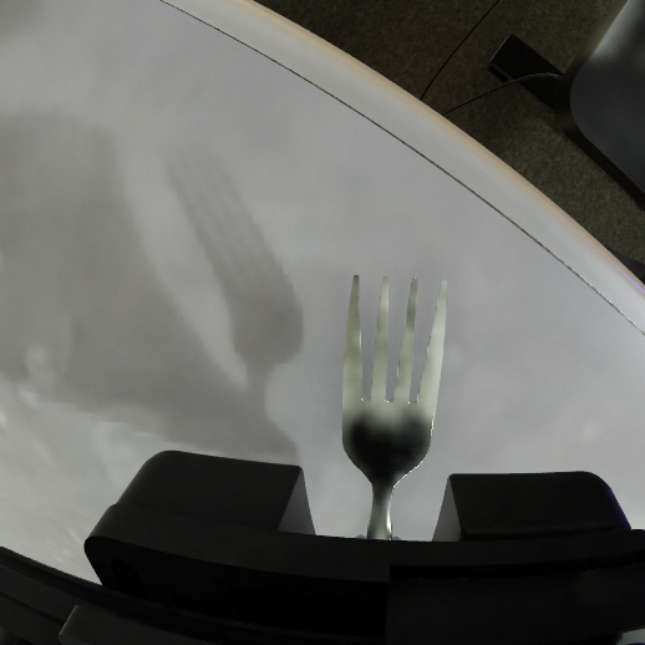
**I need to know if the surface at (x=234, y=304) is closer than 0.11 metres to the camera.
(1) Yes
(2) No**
(2)

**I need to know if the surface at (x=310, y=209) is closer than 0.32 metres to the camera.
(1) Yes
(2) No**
(1)

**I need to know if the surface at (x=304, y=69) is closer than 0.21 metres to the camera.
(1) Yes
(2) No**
(1)

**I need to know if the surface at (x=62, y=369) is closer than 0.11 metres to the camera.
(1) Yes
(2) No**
(2)

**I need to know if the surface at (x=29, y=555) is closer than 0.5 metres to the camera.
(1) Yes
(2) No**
(1)

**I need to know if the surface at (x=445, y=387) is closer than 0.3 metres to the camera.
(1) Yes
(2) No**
(1)

